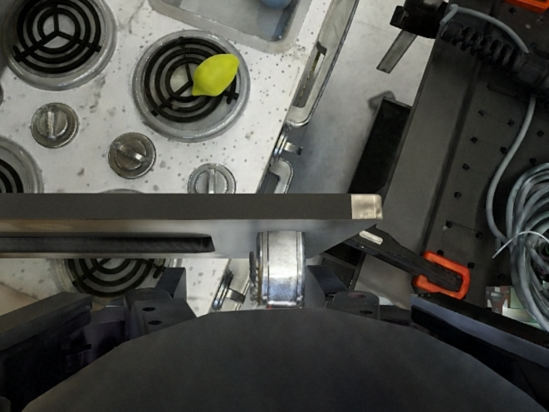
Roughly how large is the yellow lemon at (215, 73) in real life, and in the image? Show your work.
Physical size ≈ 4.4 cm
Edge pixels: (214, 96), (216, 54)
Size in the image = sqrt((216 - 214)^2 + (96 - 54)^2) = 42 px
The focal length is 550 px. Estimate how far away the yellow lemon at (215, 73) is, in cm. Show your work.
Depth = focal length * physical size / size in the image = 550 * 4.4 / 42 = 57.6 cm
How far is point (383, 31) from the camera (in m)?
1.255
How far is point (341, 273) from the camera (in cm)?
107.1
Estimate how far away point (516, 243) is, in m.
0.396
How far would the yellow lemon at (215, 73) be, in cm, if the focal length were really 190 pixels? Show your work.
Depth = focal length * physical size / size in the image = 190 * 4.4 / 42 = 19.9 cm
